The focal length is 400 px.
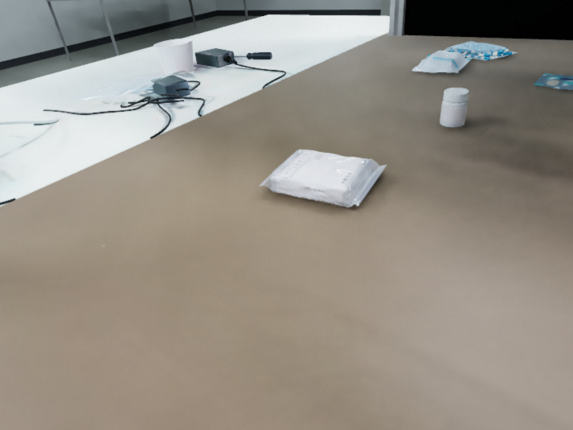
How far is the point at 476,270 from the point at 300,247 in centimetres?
15.3

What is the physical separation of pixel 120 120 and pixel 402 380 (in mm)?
690

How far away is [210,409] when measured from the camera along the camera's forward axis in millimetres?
253

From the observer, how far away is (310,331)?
0.298m

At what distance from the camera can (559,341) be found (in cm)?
27.3

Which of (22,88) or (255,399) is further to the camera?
(22,88)

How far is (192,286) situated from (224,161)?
0.248 metres

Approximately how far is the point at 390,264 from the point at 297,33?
1.168 meters

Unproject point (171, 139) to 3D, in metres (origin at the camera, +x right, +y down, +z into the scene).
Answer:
(-0.184, -0.121, 0.640)

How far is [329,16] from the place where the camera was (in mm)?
1559

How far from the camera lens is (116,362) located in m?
0.289

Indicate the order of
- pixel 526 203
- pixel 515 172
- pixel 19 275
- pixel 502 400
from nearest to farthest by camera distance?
pixel 502 400, pixel 19 275, pixel 526 203, pixel 515 172

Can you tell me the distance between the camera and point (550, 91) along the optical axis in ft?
2.183

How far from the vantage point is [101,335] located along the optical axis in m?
0.312

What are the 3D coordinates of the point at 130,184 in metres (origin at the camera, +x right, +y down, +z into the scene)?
(-0.204, -0.040, 0.522)

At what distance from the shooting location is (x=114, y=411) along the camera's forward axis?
25.7 cm

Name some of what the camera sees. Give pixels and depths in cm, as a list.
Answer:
- small white bottle (448, 109): 56.6 cm
- small teal packet (558, 80): 68.1 cm
- white wrapped package (331, 172): 44.3 cm

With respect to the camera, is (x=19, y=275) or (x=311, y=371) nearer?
(x=311, y=371)
